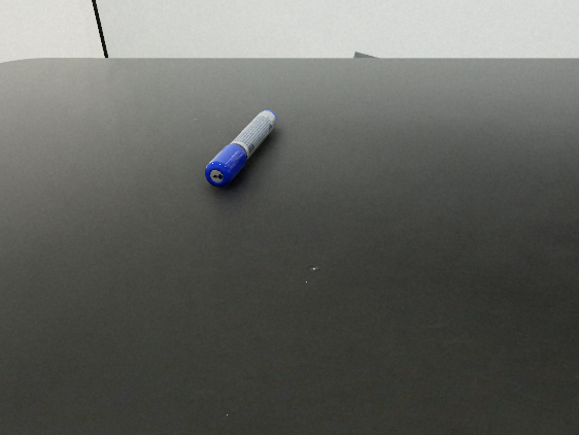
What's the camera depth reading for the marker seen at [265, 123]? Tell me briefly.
That's 0.455 m.
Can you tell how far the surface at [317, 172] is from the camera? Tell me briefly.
That's 0.391 m.
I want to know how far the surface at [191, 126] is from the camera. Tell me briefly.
I'd estimate 0.515 m.
